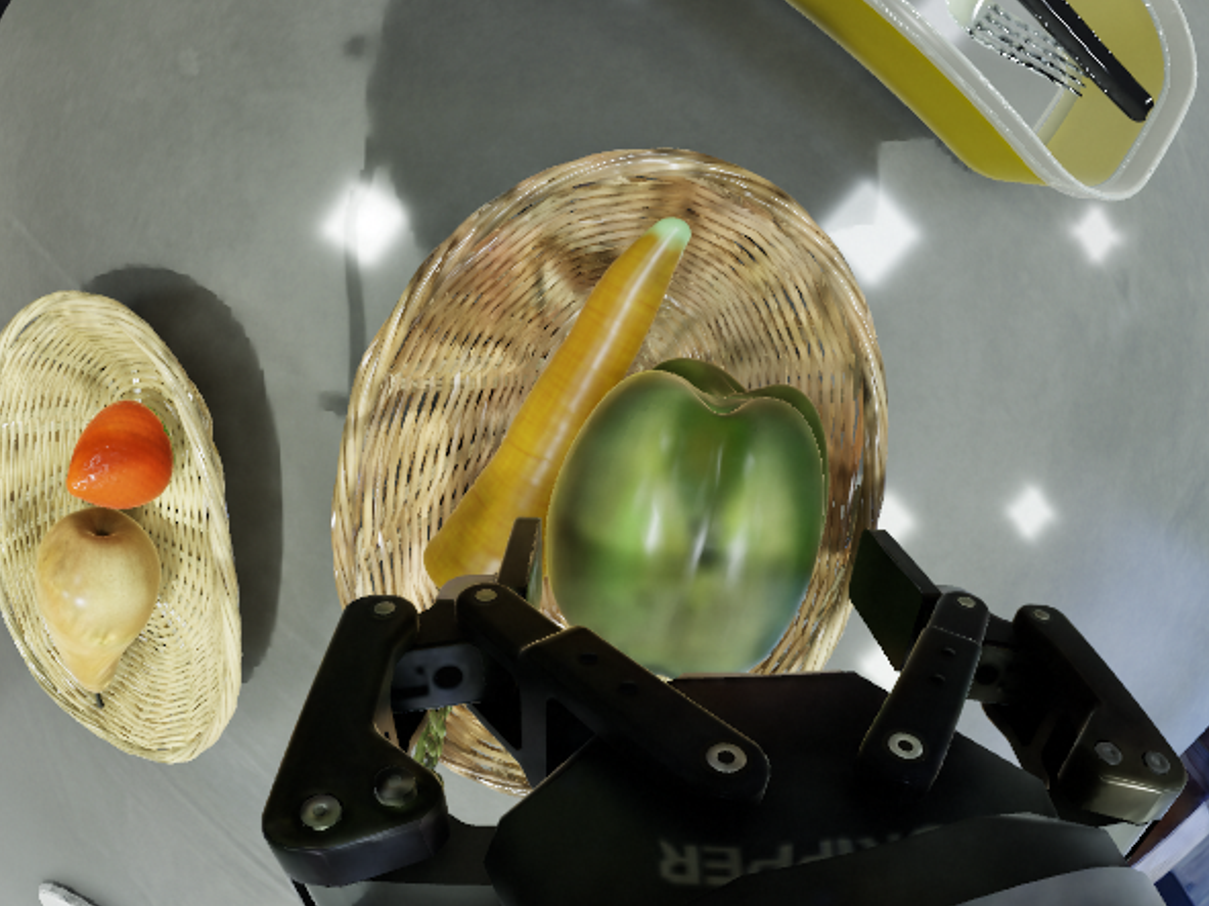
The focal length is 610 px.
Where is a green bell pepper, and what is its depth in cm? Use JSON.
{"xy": [643, 502], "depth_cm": 14.0}
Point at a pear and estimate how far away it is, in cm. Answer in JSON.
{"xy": [103, 579], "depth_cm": 19.6}
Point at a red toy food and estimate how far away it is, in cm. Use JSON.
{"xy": [113, 477], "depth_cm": 19.0}
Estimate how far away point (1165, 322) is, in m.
0.195
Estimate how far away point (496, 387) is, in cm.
20.9
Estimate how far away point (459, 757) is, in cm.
22.0
